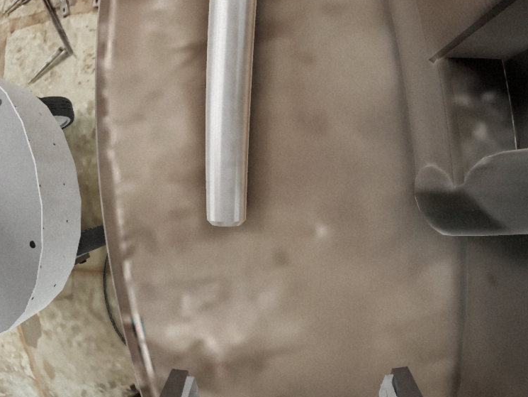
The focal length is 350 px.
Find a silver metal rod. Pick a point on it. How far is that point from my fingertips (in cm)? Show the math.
Where the fingertips would meet: at (290, 396), depth ≈ 7.7 cm
Silver metal rod: at (227, 60), depth ≈ 9.3 cm
Ahead = object depth - fingertip depth = 9.3 - 7.7 = 1.6 cm
Right of the fingertips ≈ -1.7 cm
Down from the fingertips ≈ -9.0 cm
Total distance = √(ahead² + right² + down²) = √(1.6² + (-1.7)² + (-9.0)²) = 9.3 cm
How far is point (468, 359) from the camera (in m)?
0.101
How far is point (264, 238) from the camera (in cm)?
10.6
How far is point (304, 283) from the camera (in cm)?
10.6
